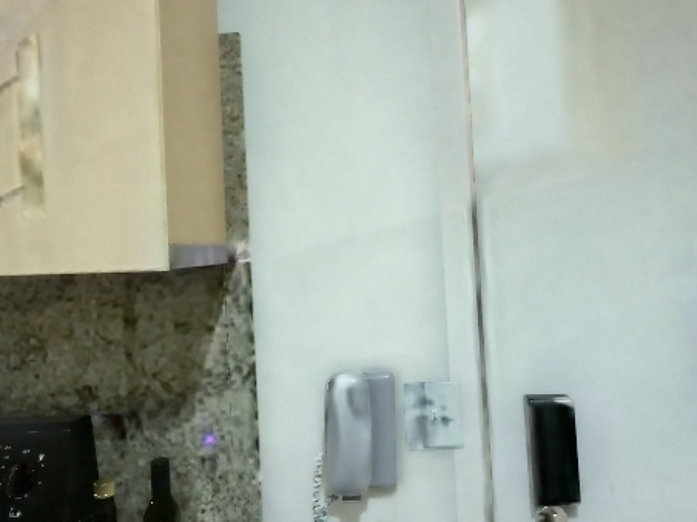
Query: Can you tell how far the dark bottle seen at [159, 511] is from the camera? [centimeters]
Result: The depth is 92.7 centimetres.
Query: Which has more distance from the camera: pixel [338, 204] or the cabinet door seen at [22, 6]?
Result: Probably pixel [338, 204].
Query: Find the distance between pixel [353, 26] and the camera. [centimeters]
Result: I'd estimate 97.9 centimetres.
Query: Checking: how far is pixel [289, 502] from my camera right now? [centimeters]
Result: Depth: 100.1 centimetres.
Query: Need depth of pixel [326, 518] from the camera. [centimeters]
Result: The camera is 97.4 centimetres from pixel [326, 518].
Query: What distance is pixel [659, 362] from the camera at? [centimeters]
Result: 96.4 centimetres.
